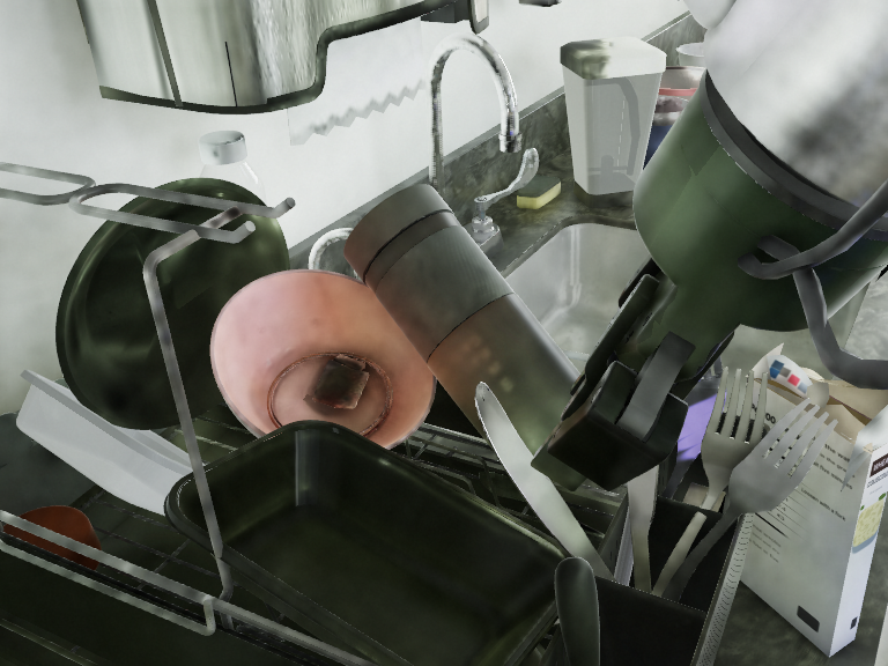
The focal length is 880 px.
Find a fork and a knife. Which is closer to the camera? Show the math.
Fork: pixel (749, 481), depth ≈ 45.6 cm
Knife: pixel (491, 420), depth ≈ 39.3 cm
Depths: 39.3 < 45.6
Closer: knife
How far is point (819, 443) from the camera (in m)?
0.45
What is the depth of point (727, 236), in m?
0.24
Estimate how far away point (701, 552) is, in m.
0.47
